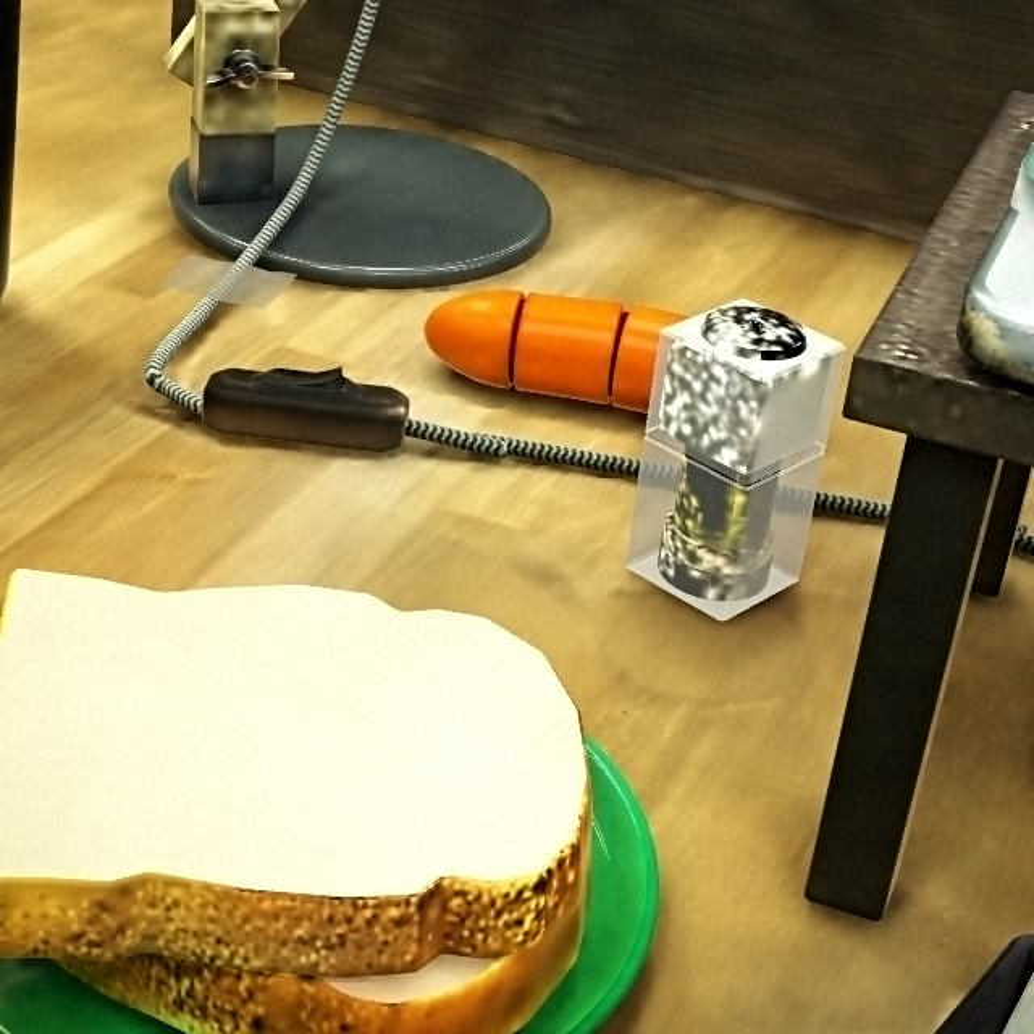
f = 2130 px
Distance between the small clear block seen at <740, 367> and the lamp cord switch seen at <382, 411> please
I need it in cm. Roughly is fine.
Answer: about 14 cm
What width must the gripper clear to close on the lamp cord switch, in cm? Roughly is fine.
Answer: about 2 cm
How wide is the small clear block, for grasping purposes, in cm? Roughly is fine.
Answer: about 5 cm
Find the depth of the small clear block. I need it in cm. Roughly is fine.
Answer: about 57 cm
Which lies at a shorter distance from the camera: the lamp cord switch or the dark brown small stool?
Answer: the dark brown small stool
Among the small clear block and the lamp cord switch, which one is larger lengthwise?
Answer: the small clear block
